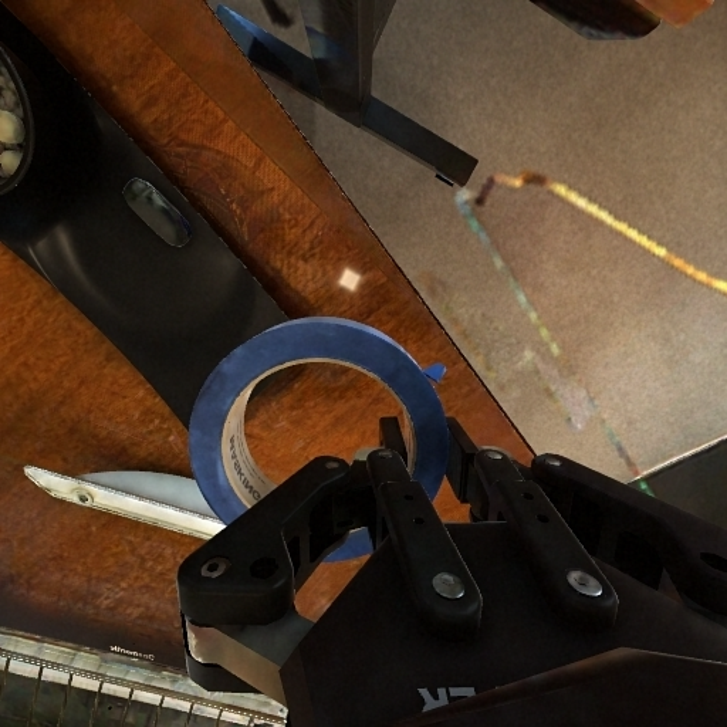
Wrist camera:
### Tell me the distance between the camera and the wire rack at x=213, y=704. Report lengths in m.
0.240

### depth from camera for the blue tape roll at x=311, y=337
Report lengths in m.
0.140

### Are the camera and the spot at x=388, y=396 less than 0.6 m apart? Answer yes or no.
yes

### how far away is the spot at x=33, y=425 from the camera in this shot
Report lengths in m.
0.263

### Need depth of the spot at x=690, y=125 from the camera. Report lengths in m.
0.910

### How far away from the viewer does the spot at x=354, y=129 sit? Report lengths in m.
0.894

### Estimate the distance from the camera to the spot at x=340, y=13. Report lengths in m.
0.439

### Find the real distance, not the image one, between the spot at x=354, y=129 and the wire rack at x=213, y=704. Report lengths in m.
1.038

